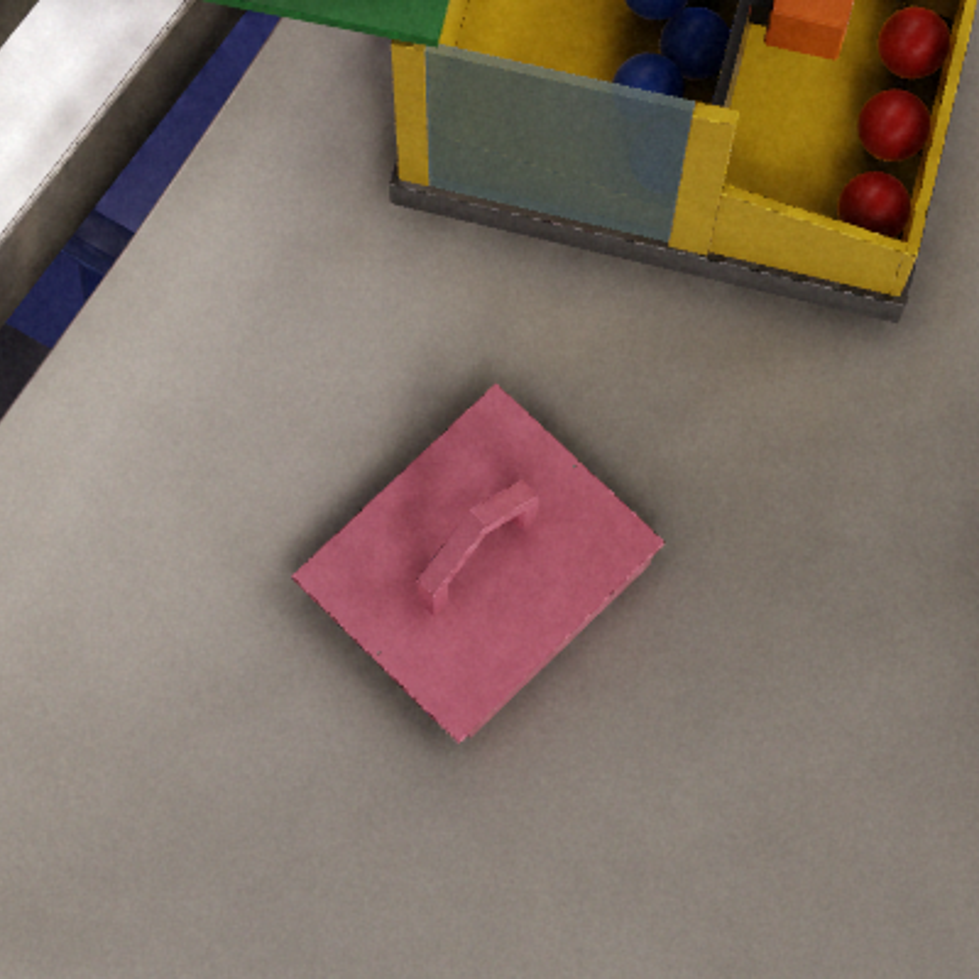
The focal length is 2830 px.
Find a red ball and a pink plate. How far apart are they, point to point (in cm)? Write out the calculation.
Red ball: pixel (921, 30), depth ≈ 70.5 cm
Pink plate: pixel (476, 527), depth ≈ 66.8 cm
Gap in the image plane ≈ 16.8 cm
Depth gap = 70.5 - 66.8 = 3.7 cm
Distance = √(gap in the image plane² + depth gap²) = √(16.8² + 3.7²) = 17.2 cm
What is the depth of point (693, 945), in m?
0.681
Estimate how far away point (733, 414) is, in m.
0.718
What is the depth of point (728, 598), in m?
0.704
